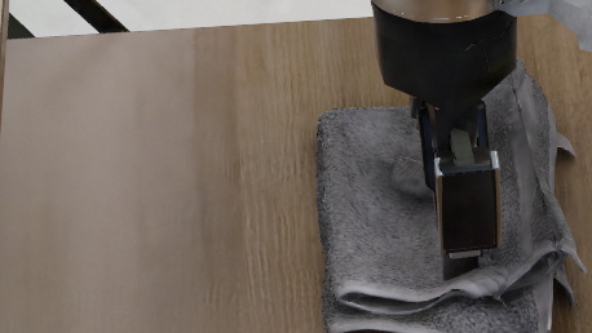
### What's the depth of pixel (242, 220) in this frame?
1.72 meters.

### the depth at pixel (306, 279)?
1.68 meters.

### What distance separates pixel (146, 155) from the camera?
1.77 meters.

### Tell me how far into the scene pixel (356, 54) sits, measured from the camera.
1.83 meters.

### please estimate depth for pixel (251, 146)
1.77 meters.

